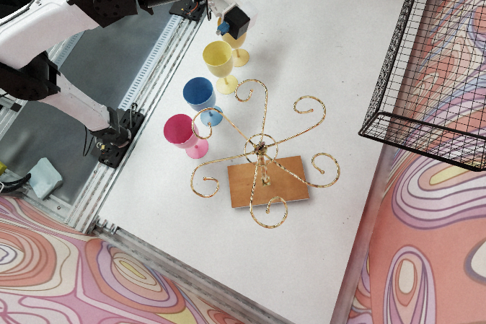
Input: Need depth of the pale blue block at pixel (40,174) from the camera.
Output: 83.5 cm
Input: How much jaw opening does the yellow wine glass at pixel (213,51) require?
Output: 7.0 cm
Input: I want to know how far the pink wine glass at pixel (177,134) is from the camera.
Output: 70.1 cm
Input: Find the real distance, not the image one, between the pink wine glass at pixel (177,134) and the pale blue block at pixel (40,174).
Output: 51.7 cm
